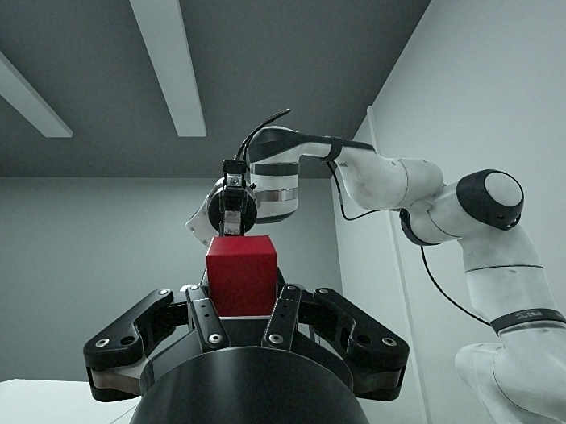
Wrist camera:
pixel (x=378, y=160) range from camera: 547 mm.
pixel (x=257, y=293) depth value: 164 mm.
pixel (x=380, y=163) depth: 547 mm.
depth reading for pixel (x=376, y=10): 1711 mm.
camera range to pixel (x=245, y=289): 162 mm.
sensor-to-pixel (x=108, y=418) distance: 605 mm.
distance camera to pixel (x=148, y=409): 48 mm.
